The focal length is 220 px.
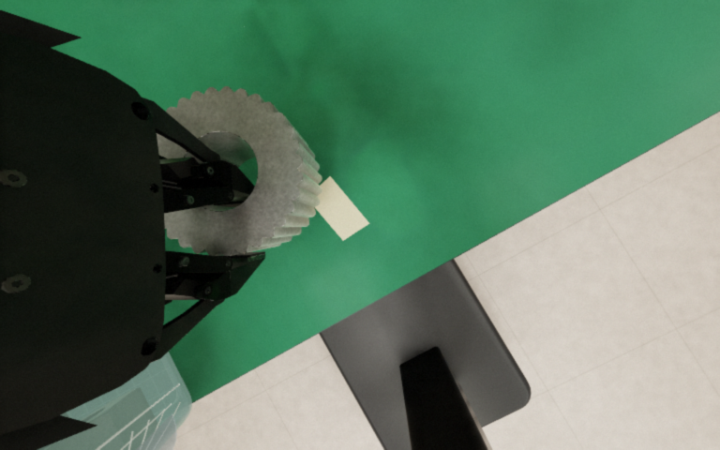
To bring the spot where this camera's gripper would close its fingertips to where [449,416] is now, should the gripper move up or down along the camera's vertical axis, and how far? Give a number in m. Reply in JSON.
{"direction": "down", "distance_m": 0.448}

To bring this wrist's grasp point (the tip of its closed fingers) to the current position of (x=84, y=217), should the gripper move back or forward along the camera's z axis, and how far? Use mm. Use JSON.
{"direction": "back", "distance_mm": 119}

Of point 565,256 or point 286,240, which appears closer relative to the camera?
point 286,240

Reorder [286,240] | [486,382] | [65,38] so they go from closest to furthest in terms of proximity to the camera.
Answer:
[65,38] < [286,240] < [486,382]

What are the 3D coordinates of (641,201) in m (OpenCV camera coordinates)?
(1.232, -0.105, 0.956)

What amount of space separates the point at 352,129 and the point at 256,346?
0.245 metres

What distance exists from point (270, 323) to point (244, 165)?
0.169m

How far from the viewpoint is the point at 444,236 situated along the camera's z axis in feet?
0.696

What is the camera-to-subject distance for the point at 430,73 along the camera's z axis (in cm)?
21.3

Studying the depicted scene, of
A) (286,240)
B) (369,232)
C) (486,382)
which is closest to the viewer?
(286,240)

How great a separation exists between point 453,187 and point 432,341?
0.744m

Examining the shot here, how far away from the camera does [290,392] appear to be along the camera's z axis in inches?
43.36

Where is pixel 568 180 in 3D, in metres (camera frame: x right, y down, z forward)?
(0.193, -0.041, 0.202)

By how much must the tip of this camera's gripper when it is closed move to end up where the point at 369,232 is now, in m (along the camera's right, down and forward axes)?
(0.094, 0.004, 0.054)

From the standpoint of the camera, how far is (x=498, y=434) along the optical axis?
101.2cm

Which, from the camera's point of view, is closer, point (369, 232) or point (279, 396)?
point (369, 232)

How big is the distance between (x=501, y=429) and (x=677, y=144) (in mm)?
1480

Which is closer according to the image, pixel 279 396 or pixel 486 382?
pixel 486 382

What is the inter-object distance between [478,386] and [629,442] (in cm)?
89.0

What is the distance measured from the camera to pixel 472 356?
76.6 centimetres

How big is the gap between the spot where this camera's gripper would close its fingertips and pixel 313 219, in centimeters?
7.0

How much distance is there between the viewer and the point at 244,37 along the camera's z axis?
0.230 m

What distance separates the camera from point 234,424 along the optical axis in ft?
3.702

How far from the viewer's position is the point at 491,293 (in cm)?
101.3

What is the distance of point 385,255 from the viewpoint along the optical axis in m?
0.217

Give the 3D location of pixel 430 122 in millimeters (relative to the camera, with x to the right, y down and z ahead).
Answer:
(69, -100, 213)

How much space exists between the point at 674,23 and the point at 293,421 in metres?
1.599
